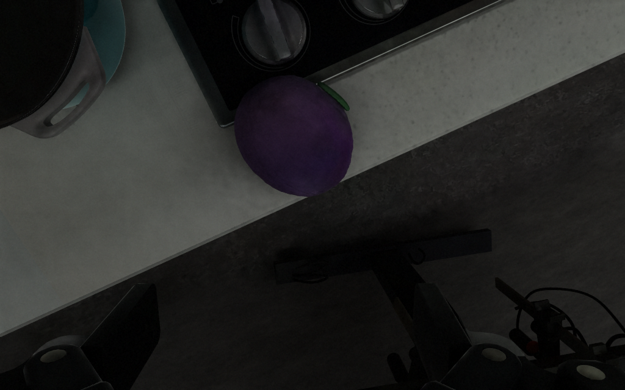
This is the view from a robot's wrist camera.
**Question:** depth of the purple plushie at (x=295, y=151)
Answer in a sentence.
**Answer:** Its depth is about 0.24 meters.

**Question:** Range to point (x=494, y=307)? Answer in a sentence.
**Answer:** It's 1.35 meters away.

**Question:** Which is the closer of the two, the hob knob at (x=273, y=38) or point (x=327, y=206)? Tell me briefly.
**Answer:** the hob knob at (x=273, y=38)

**Question:** How far is it from the hob knob at (x=273, y=38) over to the purple plushie at (x=295, y=151)? Tell me briefly.
**Answer:** About 0.08 meters apart.

**Question:** How far apart, point to point, are point (x=494, y=307) and point (x=327, y=206)? Tell me briefly.
**Answer:** Looks like 0.64 meters.

**Question:** Looking from the camera, how much further away is point (x=497, y=317) than point (x=163, y=187)? Tell me briefly.
**Answer:** Just about 1.06 meters.

**Question:** How far away from the viewer does point (x=333, y=325) sit? Tell me briefly.
**Answer:** About 1.31 meters.

